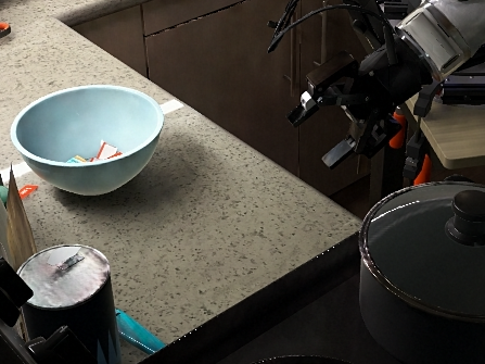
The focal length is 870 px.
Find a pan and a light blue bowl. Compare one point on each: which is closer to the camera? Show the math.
Pan: pixel (464, 343), depth ≈ 70.3 cm
Light blue bowl: pixel (126, 123), depth ≈ 113.2 cm
Compare the depths: 70.3 < 113.2
Closer to the camera: pan
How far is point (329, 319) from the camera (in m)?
0.827
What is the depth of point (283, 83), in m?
1.990
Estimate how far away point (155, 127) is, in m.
1.088
